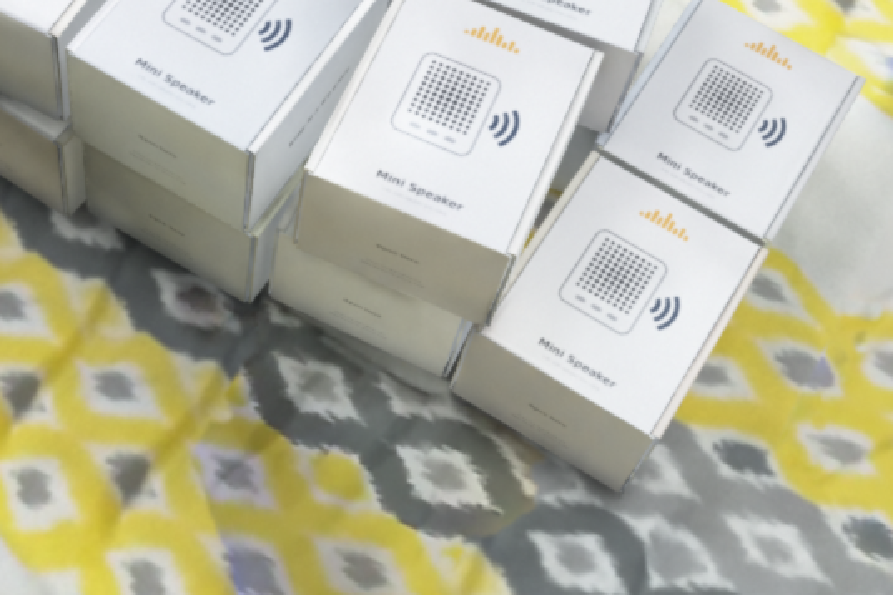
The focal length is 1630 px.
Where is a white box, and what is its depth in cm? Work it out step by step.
Location: (448, 125)
Endpoints: (382, 283), (497, 10)
Apparent size = sqrt((497 - 382)^2 + (283 - 10)^2) = 296 px
Real size ≈ 17.9 cm
Distance from the camera = focal length * real size / apparent size = 1630 * 17.9 / 296 = 98.6 cm
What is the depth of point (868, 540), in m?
1.039
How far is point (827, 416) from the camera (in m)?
1.078
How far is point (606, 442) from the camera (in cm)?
99.4
